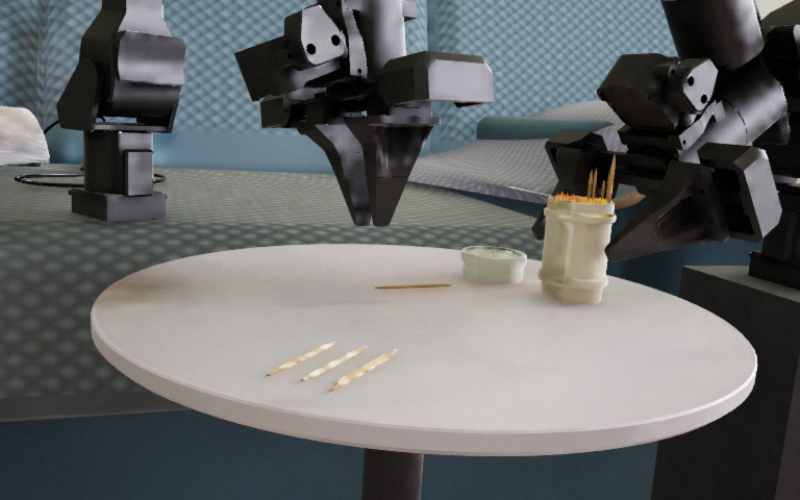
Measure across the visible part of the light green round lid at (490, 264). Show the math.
Real span ~ 4.7 cm
Opposite edges: (462, 262), (523, 268)
Span in pixels = sqrt((523 - 462)**2 + (268 - 262)**2) = 61 px
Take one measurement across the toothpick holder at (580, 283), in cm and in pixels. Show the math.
Real span ~ 7.0 cm
Opposite edges: (571, 303), (580, 202)
Span in pixels = sqrt((580 - 571)**2 + (303 - 202)**2) = 101 px
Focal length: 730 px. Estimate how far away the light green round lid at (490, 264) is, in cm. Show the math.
Distance = focal length * real span / span in pixels = 730 * 4.7 / 61 = 56.2 cm
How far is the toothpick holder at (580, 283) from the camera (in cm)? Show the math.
Distance = focal length * real span / span in pixels = 730 * 7.0 / 101 = 50.6 cm
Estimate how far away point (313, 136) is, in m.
0.50
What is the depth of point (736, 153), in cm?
44.9
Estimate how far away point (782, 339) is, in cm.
57.9
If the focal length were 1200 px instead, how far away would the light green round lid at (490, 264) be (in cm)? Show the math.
Distance = focal length * real span / span in pixels = 1200 * 4.7 / 61 = 92.5 cm
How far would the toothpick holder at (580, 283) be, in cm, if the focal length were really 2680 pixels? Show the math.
Distance = focal length * real span / span in pixels = 2680 * 7.0 / 101 = 185.7 cm
